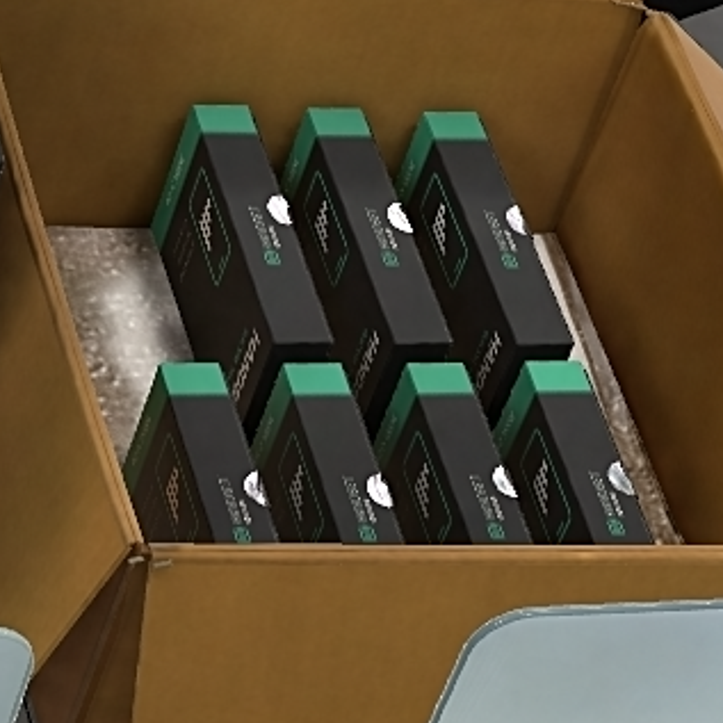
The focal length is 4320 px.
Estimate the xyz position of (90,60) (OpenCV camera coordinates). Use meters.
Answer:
(-0.163, -0.181, 2.601)

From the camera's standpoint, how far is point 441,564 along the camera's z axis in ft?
7.588

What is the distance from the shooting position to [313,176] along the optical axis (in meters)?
2.658

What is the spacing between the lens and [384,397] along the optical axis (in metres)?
2.579

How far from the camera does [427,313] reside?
256.9 centimetres

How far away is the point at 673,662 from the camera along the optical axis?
7.341 ft

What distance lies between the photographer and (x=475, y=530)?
2.456 m

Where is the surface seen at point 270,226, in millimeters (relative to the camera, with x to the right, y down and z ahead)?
(-54, -80, 2584)

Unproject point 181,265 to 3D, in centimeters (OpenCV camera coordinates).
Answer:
(-11.1, -5.9, 266.1)

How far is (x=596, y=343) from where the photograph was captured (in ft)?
9.019

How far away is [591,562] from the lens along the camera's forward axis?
2345mm

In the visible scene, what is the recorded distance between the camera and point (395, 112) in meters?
2.701

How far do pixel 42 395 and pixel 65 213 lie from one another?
347 millimetres

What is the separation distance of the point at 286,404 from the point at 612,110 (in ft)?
1.189
